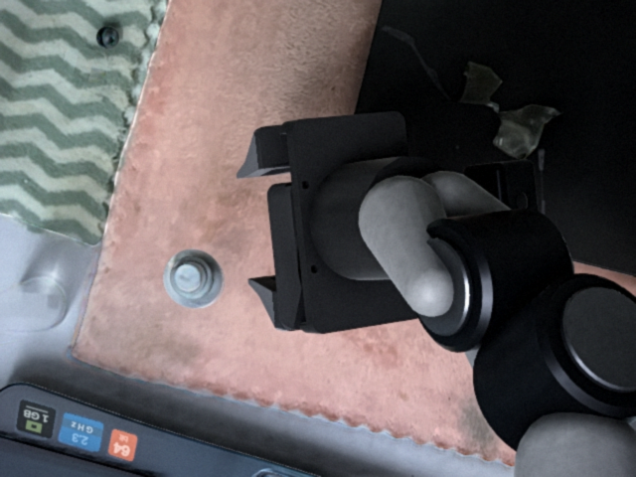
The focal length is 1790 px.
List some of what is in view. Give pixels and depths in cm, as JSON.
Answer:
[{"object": "dark round knob", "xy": [109, 36], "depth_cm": 99.4}]

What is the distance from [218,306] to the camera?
39.51 inches

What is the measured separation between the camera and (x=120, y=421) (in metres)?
0.96

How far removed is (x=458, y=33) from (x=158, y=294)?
0.734ft

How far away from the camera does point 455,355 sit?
100.7 centimetres

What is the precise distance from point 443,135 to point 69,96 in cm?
21.2

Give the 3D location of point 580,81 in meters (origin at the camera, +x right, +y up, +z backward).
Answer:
(0.148, 0.088, -1.008)

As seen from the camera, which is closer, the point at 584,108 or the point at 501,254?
the point at 501,254

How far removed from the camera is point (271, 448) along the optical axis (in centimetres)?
100.8

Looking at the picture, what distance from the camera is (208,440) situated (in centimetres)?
100.7

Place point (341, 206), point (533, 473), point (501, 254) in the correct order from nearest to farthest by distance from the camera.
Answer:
point (533, 473) < point (501, 254) < point (341, 206)

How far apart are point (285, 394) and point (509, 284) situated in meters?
0.28

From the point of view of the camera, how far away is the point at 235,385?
3.288 ft

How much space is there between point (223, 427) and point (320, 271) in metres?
0.19

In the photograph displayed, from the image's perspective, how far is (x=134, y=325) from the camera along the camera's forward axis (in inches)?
39.44

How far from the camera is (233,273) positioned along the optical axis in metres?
1.00

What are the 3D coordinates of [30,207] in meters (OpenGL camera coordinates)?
(-0.161, 0.018, -1.003)
